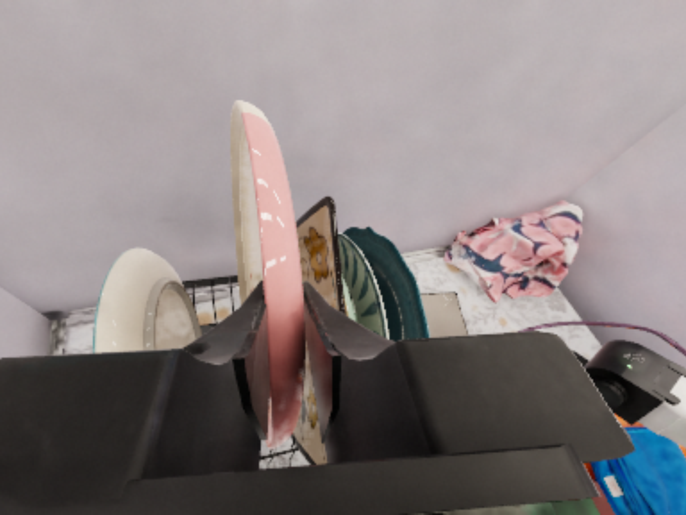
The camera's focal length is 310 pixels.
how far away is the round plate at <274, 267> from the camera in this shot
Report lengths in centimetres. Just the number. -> 10.8
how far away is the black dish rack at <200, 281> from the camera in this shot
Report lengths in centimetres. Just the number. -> 36.8
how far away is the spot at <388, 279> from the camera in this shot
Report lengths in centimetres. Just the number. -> 30.0
